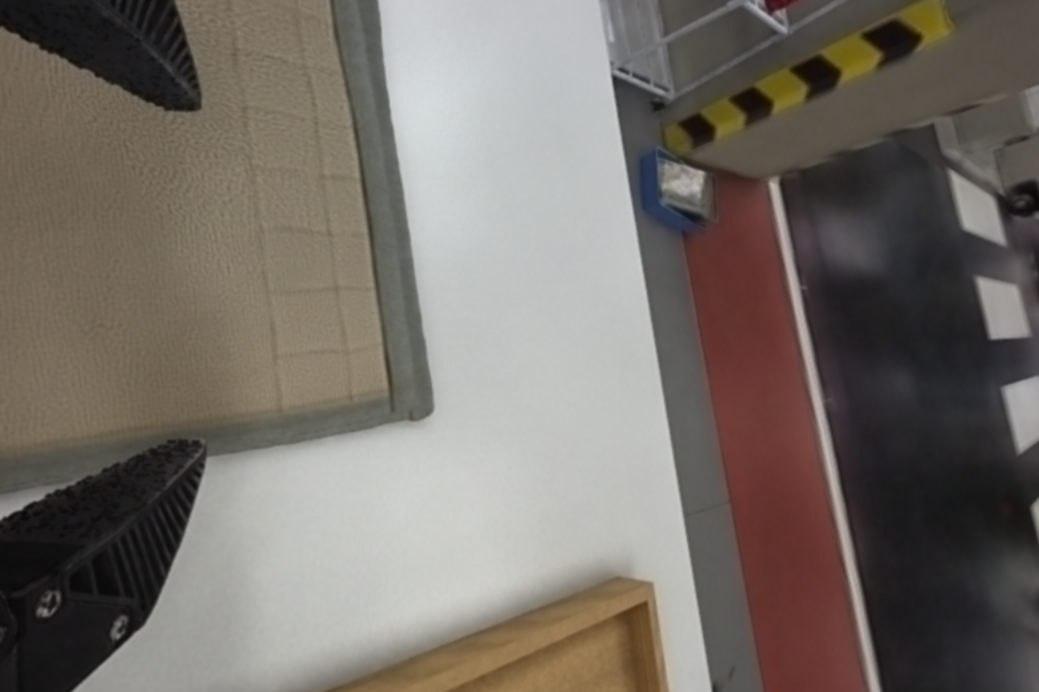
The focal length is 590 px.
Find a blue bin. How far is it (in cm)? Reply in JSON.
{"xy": [667, 196], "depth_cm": 196.6}
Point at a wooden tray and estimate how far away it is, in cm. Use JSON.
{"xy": [508, 650], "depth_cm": 28.4}
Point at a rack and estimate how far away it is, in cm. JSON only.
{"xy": [636, 55], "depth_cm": 176.6}
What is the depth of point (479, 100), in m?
0.377
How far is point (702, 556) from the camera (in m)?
1.808
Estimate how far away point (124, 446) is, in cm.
22.0
